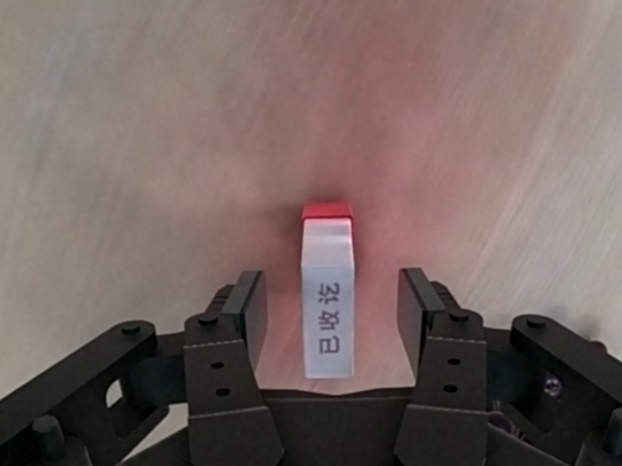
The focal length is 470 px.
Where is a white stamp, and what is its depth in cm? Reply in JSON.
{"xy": [329, 252], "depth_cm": 12.6}
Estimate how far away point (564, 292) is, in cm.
18.4
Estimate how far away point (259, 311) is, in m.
0.141
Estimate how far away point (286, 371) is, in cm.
19.9
